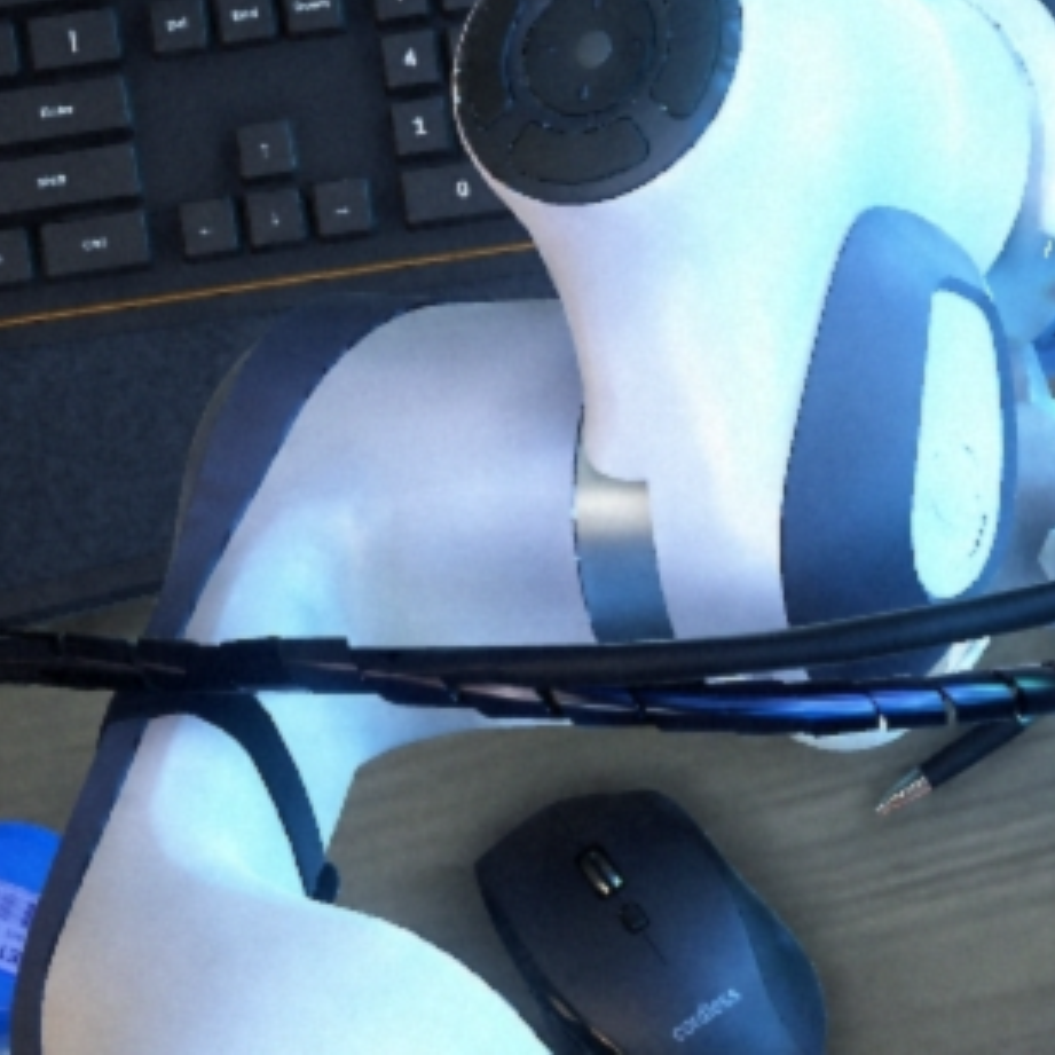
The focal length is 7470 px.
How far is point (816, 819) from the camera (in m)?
2.04
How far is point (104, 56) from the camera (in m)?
2.04
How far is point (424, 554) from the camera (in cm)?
162.5
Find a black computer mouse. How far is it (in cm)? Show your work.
Location: (671, 922)
Edges: (536, 1003), (757, 893)
Size in pixels = sqrt((757 - 536)^2 + (1003 - 893)^2) = 247 px
True size: about 6.7 cm
Distance from the camera = focal length * true size / size in pixels = 7470 * 6.7 / 247 = 202.6 cm
